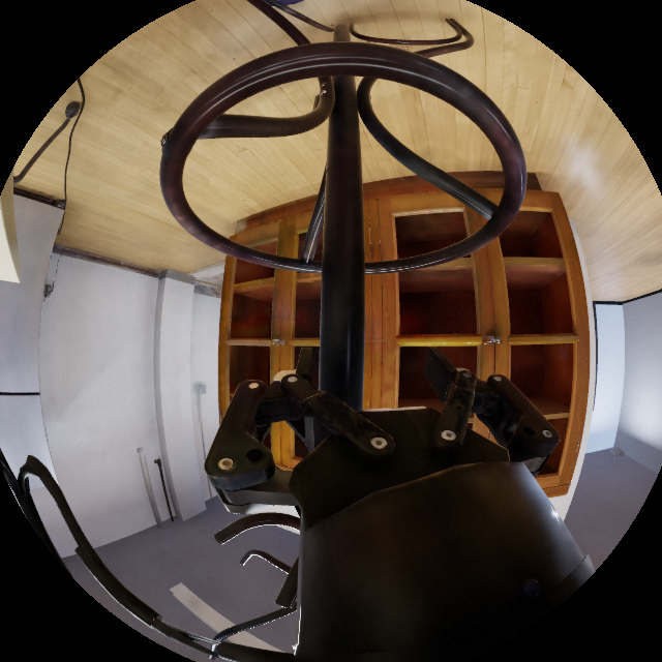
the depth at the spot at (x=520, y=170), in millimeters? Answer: 101 millimeters.
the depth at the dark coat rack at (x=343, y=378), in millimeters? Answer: 186 millimeters.
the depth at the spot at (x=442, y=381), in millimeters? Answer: 136 millimeters.
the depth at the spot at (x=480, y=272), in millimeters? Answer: 791 millimeters.
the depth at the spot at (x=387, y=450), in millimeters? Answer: 70 millimeters.
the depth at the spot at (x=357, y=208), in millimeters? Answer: 200 millimeters.
